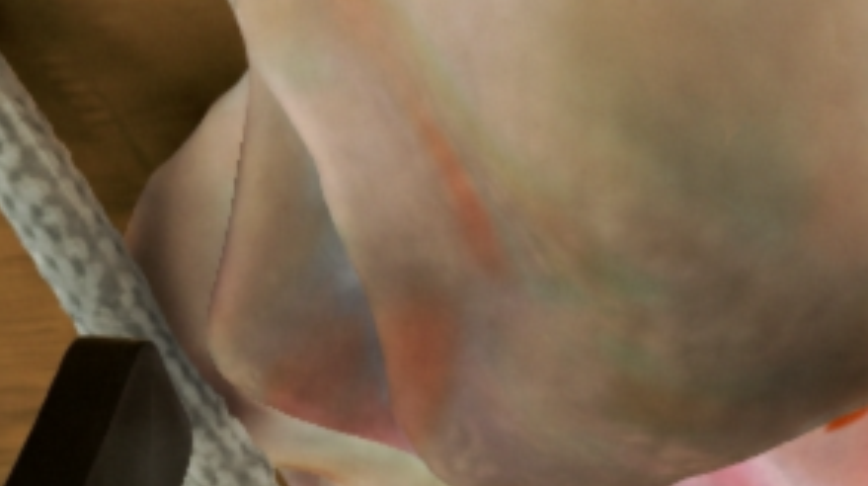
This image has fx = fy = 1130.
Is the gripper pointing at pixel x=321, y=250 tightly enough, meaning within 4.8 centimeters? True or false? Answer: true
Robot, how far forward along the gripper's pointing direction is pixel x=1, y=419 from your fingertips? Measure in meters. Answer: Approx. 0.062 meters.
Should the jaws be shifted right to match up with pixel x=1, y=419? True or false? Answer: false
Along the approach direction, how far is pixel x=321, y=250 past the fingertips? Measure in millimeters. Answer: 15 millimeters forward.
